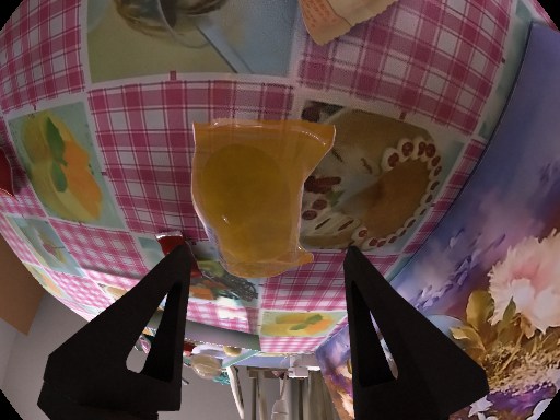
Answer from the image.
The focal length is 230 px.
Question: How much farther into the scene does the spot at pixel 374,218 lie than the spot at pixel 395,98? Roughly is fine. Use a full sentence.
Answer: In this image, the spot at pixel 374,218 is behind the spot at pixel 395,98 by roughly 6cm.

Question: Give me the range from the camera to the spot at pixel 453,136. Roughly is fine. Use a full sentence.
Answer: The z-distance from the camera to the spot at pixel 453,136 is 11cm.

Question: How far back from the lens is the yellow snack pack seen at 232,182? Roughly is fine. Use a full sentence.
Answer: The range from the camera to the yellow snack pack seen at 232,182 is 9cm.

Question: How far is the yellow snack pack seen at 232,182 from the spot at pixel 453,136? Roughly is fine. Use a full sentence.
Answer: The yellow snack pack seen at 232,182 and the spot at pixel 453,136 are 14cm apart.

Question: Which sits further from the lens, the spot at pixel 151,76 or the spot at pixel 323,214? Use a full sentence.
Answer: Of the two, the spot at pixel 323,214 and the spot at pixel 151,76, the farther is the spot at pixel 323,214.

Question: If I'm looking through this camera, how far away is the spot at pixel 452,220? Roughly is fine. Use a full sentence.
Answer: The distance from the camera to the spot at pixel 452,220 is 15cm.

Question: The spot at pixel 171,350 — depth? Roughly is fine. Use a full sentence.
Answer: The z-distance from the camera to the spot at pixel 171,350 is 8cm.

